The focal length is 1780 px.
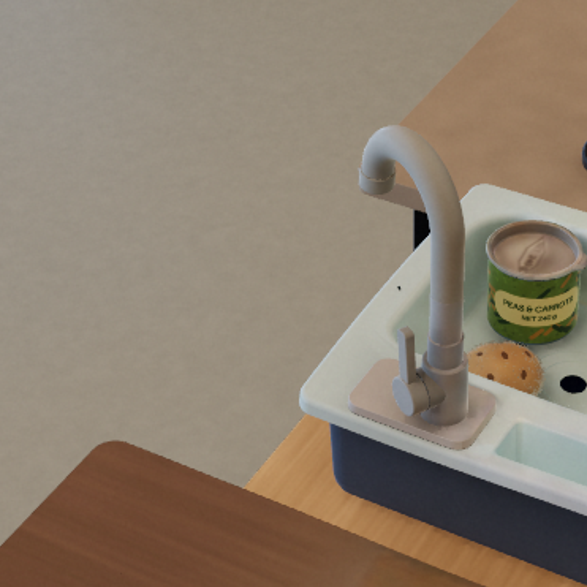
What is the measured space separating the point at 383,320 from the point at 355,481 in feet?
0.354

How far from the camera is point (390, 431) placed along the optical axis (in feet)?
3.521

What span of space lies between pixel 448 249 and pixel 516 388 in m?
0.193

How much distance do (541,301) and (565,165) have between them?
298 millimetres

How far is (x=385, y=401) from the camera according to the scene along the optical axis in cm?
108.4

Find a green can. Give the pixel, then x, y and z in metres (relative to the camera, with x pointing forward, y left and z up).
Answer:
(541, 309), at (1.194, -0.167, -0.011)

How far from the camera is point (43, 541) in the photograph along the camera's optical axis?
997 mm

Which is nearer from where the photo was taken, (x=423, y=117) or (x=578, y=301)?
(x=578, y=301)

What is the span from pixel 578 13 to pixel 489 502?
71.6cm

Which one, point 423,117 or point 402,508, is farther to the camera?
point 423,117

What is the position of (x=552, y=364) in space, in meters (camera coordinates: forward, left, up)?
(1.203, -0.176, -0.048)

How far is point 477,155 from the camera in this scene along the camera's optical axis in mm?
1476

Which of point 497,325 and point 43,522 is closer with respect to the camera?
point 43,522

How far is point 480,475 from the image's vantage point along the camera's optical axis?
1051mm

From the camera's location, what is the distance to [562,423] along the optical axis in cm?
107.1

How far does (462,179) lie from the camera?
1.450 meters

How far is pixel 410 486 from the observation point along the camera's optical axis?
109.7 centimetres

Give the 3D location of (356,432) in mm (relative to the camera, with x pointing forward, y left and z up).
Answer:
(1087, -39, -85)

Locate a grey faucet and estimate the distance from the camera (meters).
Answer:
[427, 393], 1.043 meters
